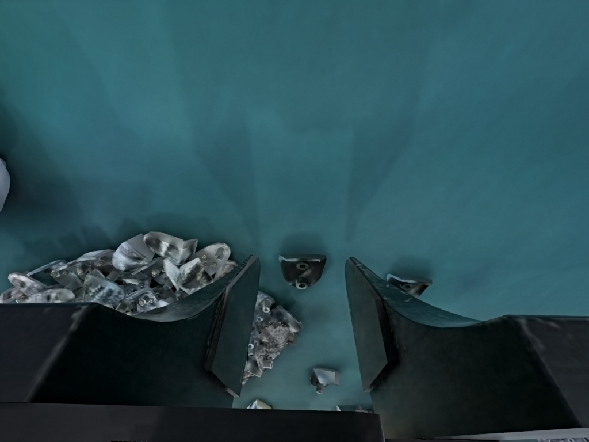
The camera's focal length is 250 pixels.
(1) Fingertips: closer than 0.2 m to point <579, 37>?
Solution: Yes
(2) how far ahead along the gripper direction is point <236, 157>
I need it in m. Digits only.
Solution: 0.029
(3) is it lined up with point <236, 157> within 0.03 m or not
Solution: No
